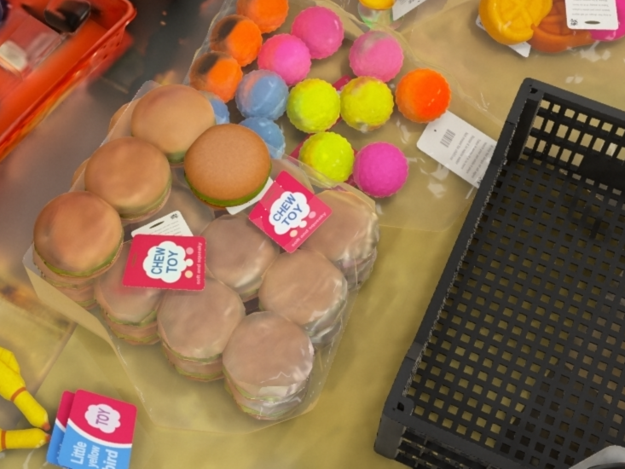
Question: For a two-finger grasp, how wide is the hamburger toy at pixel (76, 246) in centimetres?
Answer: 8.7 centimeters

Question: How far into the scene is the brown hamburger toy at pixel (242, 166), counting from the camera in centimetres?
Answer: 117.6 centimeters

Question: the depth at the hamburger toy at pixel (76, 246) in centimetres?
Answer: 114.4 centimeters

